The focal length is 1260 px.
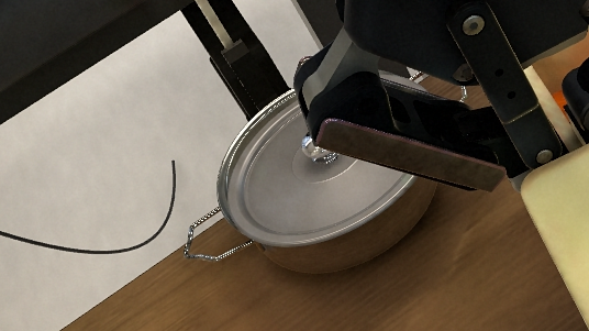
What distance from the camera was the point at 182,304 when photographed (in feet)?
1.842

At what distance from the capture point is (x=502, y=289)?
488 mm

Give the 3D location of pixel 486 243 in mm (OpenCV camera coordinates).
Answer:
(78, 32, 508)

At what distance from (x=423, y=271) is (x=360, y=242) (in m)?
0.028

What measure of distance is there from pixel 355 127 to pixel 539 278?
0.575 feet

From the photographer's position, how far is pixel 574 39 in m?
0.339

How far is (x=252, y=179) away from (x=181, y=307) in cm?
6.6

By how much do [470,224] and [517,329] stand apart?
6.0cm

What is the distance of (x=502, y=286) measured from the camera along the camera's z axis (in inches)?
19.24

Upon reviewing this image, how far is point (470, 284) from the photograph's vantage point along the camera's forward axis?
1.629 ft

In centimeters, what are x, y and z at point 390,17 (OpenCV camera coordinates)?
(2.5, -3.8, 32.1)

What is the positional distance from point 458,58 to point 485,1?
0.020 m

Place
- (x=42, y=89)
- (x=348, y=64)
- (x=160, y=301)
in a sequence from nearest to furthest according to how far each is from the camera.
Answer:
(x=348, y=64) → (x=160, y=301) → (x=42, y=89)

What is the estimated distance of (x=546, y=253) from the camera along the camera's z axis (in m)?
0.490

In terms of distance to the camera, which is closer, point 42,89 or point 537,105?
point 537,105

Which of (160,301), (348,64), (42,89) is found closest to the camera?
(348,64)

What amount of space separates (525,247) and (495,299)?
2.6 cm

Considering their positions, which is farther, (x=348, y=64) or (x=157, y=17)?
(x=157, y=17)

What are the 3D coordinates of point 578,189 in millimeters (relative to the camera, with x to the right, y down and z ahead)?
(79, 7, 348)

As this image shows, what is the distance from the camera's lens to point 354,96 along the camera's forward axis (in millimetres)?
331

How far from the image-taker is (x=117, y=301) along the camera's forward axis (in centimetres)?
58.2

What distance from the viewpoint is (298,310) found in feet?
1.732

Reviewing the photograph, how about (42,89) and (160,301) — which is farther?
(42,89)
